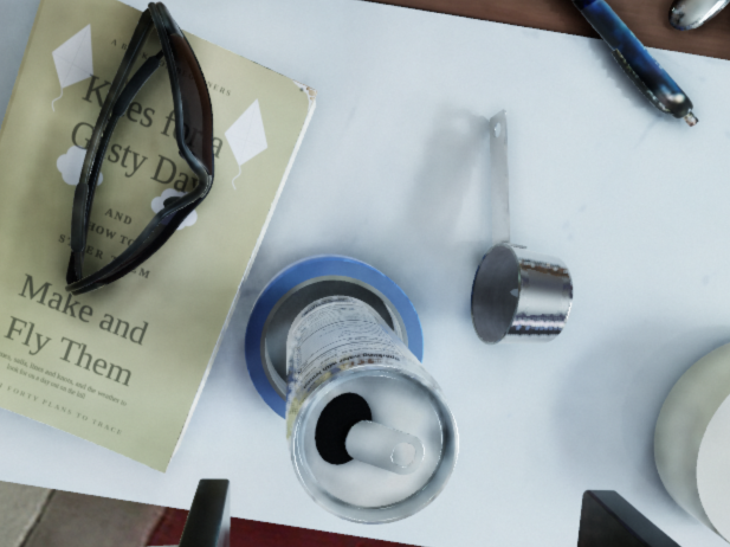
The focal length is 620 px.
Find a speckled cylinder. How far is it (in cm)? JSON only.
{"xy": [353, 378], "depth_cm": 19.9}
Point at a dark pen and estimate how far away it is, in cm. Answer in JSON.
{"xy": [620, 43], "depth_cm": 31.3}
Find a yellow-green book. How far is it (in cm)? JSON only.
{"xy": [83, 365], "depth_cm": 32.1}
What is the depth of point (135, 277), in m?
0.312
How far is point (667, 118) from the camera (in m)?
0.327
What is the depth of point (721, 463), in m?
0.321
